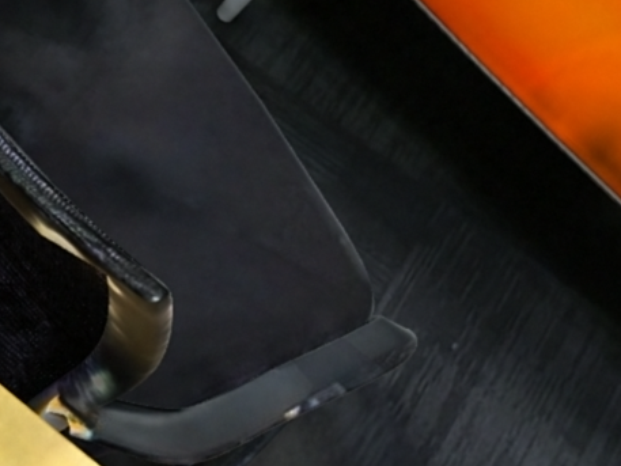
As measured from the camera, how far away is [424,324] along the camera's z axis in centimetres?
203.2

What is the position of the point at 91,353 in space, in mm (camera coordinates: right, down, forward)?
(-157, 87, 1105)

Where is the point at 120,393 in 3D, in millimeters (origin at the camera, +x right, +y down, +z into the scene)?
(-138, 117, 1118)

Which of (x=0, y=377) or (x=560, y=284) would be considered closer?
(x=0, y=377)

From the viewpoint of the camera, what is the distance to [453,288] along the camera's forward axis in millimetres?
2070

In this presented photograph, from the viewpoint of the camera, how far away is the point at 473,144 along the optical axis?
2.18m

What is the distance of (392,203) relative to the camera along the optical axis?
2093 millimetres

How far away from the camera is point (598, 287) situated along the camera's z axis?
7.065ft

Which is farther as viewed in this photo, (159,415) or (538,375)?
(538,375)

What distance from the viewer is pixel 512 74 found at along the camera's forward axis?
1.79m

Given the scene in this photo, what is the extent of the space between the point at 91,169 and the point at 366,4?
0.89 meters

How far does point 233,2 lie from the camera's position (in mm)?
2084

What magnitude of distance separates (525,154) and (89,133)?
3.030ft

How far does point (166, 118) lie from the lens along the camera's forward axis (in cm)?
146.5

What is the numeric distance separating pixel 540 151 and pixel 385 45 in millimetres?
262

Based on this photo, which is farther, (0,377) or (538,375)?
(538,375)

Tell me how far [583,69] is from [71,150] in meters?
0.67

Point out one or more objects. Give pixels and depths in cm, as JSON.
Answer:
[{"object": "black mesh chair", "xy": [143, 178], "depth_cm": 143.1}]
